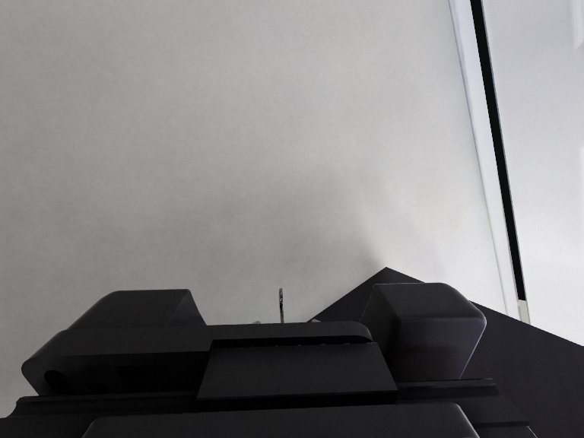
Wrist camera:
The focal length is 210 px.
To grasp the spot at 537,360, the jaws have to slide right.
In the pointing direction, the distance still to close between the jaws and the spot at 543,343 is 0.03 metres.
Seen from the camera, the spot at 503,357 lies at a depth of 0.21 metres.
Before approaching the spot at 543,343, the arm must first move 0.26 metres to the right and 0.07 metres down.
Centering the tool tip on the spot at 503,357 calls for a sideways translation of 0.22 metres to the right.
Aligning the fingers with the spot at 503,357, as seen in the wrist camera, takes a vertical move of 0.08 metres down.
